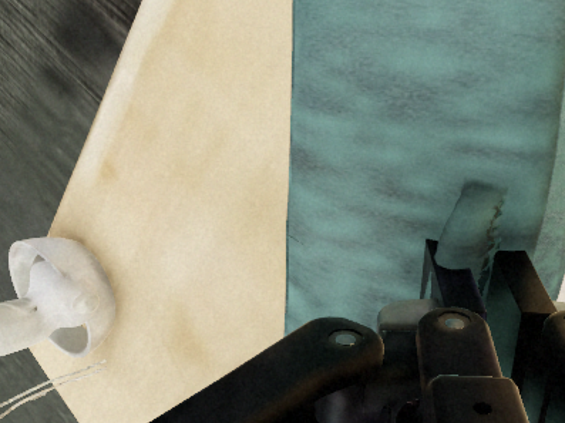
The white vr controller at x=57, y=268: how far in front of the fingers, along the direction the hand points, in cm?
35.2 centimetres more.
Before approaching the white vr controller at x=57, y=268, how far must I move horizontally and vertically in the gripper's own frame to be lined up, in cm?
Move 22.6 centimetres left and 16.3 centimetres down.
